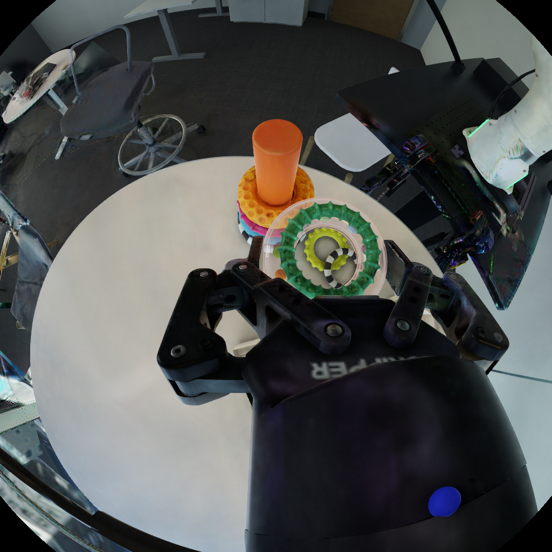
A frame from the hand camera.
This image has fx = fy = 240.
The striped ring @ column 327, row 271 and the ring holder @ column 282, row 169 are 17.7 cm apart.
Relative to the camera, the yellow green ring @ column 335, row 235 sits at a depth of 34.7 cm.
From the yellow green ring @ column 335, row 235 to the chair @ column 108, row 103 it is 127.1 cm.
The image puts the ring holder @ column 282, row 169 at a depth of 18.7 cm.
